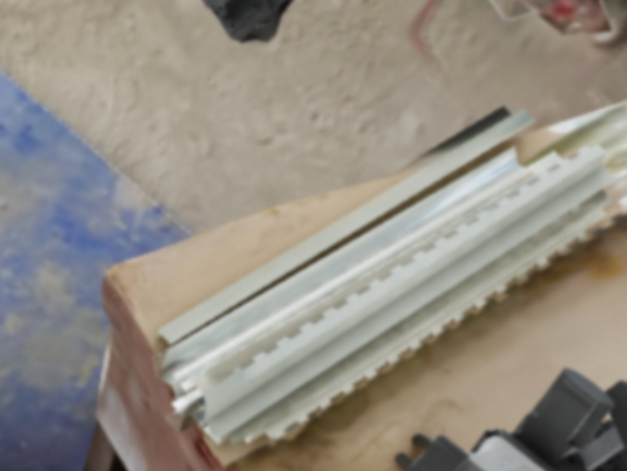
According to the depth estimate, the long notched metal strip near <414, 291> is 2.54 m from the camera.
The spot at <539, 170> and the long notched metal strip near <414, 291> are 0.25 m apart.
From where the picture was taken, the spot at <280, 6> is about 2.38 m away.
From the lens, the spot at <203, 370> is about 2.45 m away.
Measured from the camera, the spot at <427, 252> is 2.54 m away.
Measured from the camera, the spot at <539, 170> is 2.69 m away.
